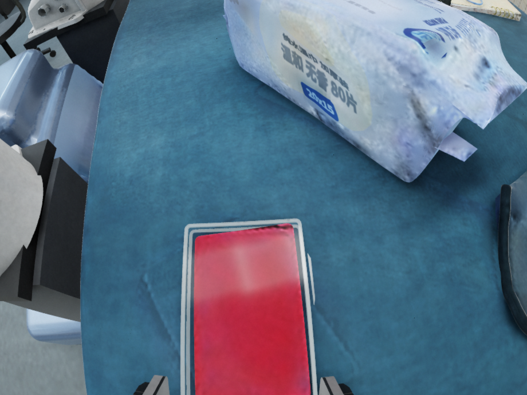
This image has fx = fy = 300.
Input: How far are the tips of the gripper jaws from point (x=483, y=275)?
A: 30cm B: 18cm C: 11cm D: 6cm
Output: B
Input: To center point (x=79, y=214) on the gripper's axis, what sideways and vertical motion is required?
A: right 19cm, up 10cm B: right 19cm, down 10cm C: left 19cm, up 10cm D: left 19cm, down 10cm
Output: C
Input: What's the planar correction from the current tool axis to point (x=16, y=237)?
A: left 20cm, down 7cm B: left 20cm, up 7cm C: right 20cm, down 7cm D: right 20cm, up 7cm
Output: B
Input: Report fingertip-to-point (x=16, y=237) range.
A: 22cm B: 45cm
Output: A
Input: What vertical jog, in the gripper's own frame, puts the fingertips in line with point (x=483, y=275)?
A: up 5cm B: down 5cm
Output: A
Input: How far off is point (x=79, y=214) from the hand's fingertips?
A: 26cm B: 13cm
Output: A
